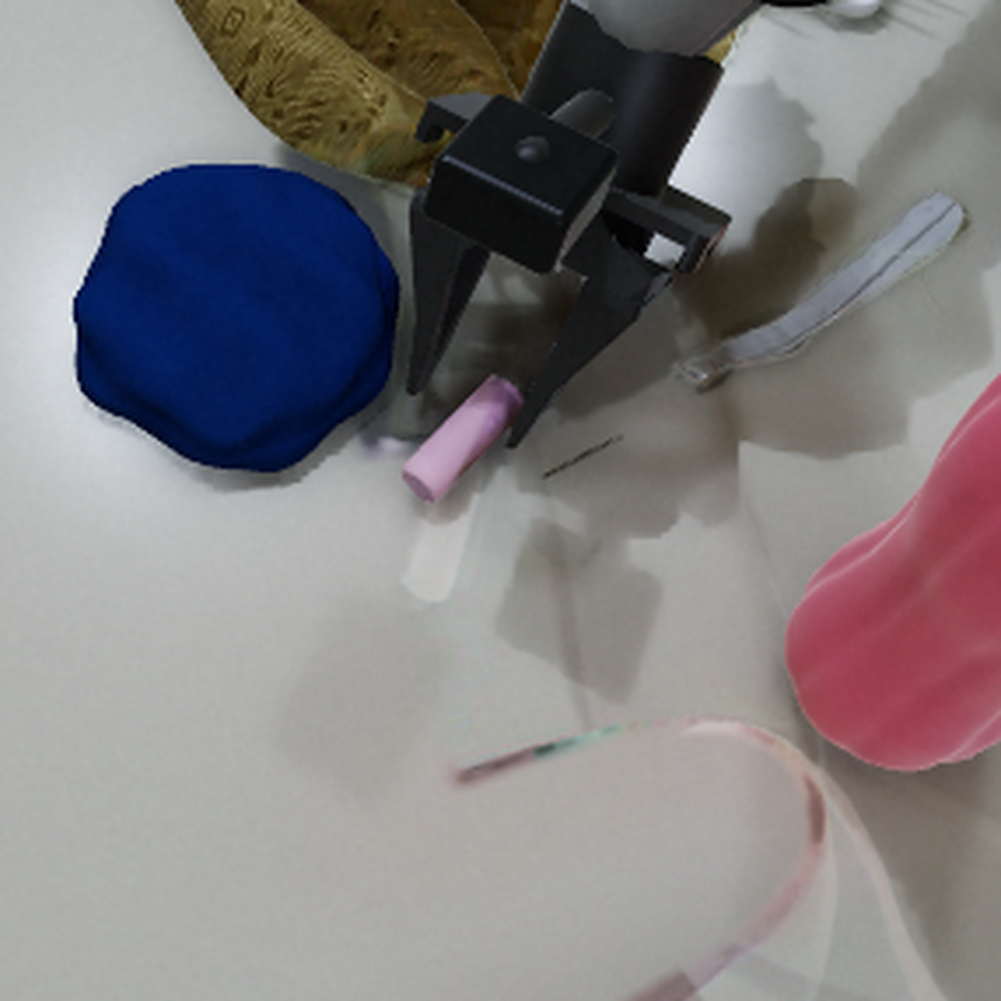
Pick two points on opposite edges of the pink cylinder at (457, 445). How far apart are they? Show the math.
Actual size: about 5.2 cm
Edges: (413, 490), (514, 388)
Apparent size = sqrt((514 - 413)^2 + (490 - 388)^2) = 144 px
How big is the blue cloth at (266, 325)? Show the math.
Actual size: about 11.9 cm
Edges: (94, 252), (388, 378)
Apparent size = sqrt((388 - 94)^2 + (378 - 252)^2) = 320 px
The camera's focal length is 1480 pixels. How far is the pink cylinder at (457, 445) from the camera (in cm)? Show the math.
Distance from the camera = focal length * actual size / apparent size = 1480 * 5.2 / 144 = 53.4 cm
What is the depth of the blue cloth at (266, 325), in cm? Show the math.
Distance from the camera = focal length * actual size / apparent size = 1480 * 11.9 / 320 = 55.0 cm
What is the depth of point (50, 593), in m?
0.519
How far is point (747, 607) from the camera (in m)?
0.523
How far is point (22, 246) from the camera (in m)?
0.573
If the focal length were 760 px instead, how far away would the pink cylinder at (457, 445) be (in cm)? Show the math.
Distance from the camera = focal length * actual size / apparent size = 760 * 5.2 / 144 = 27.4 cm
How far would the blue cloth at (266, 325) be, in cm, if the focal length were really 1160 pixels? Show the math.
Distance from the camera = focal length * actual size / apparent size = 1160 * 11.9 / 320 = 43.1 cm
